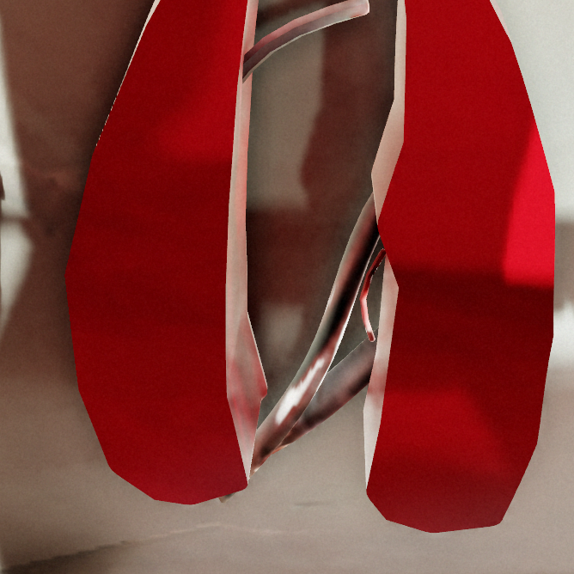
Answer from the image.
Prompt: Under 5.4 inches from the camera, the red handled pliers seen at (456, 215)? Reply YES or NO.
Response: YES.

Prompt: I need to know which is nearer the camera, the spot at (434, 97) or the spot at (72, 357).
Response: The spot at (434, 97).

Prompt: Determine the distance from the spot at (434, 97) to the spot at (236, 403). Measure in inches. No need to be exact.
Response: 2 inches.

Prompt: For this image, determine the depth of the spot at (236, 403). Measure in inches. No need to be exact.
Response: 5 inches.

Prompt: i need the depth for the spot at (13, 56)
Measure in inches. No need to be exact.
Response: 4 inches.

Prompt: Could you estimate how far the spot at (314, 105) is from the camera in inches? No need to be exact.
Response: 4 inches.

Prompt: The spot at (314, 105) is how far from the red handled pliers seen at (456, 215) in inches? No need to be exact.
Response: 1 inch.

